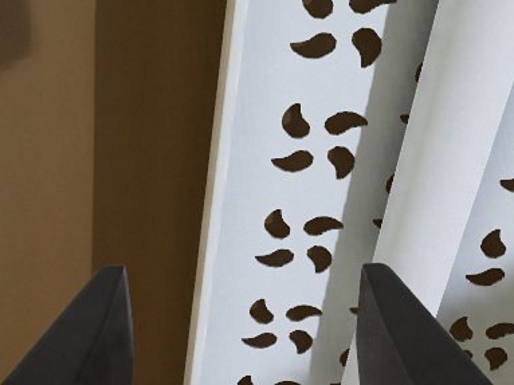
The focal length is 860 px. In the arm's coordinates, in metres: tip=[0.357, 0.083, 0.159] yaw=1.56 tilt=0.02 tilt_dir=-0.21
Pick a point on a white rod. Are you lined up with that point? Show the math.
White rod: at (428, 223)
Spot straight below the gripper: (242, 24)
Gap right in the picture: about 0.037 m
Gap up in the picture: about -0.039 m
Picture right, in the arm's axes = (cos(yaw), sin(yaw)) = (cos(1.56), sin(1.56)) = (0.011, 1.000)
Picture up, in the arm's axes = (-sin(yaw), cos(yaw)) = (-1.000, 0.011)
Move = gap right * picture right + gap up * picture up = 0.037 * (0.011, 1.000) + (-0.039) * (-1.000, 0.011) = (0.039, 0.037) m
New position = tip + move = (0.357, 0.083) + (0.039, 0.037) = (0.396, 0.120) m
Distance to move = sqrt(0.039^2 + 0.037^2) = 0.054 m
Lined up (within 0.02 m)? 0.054 >= 0.02, so no
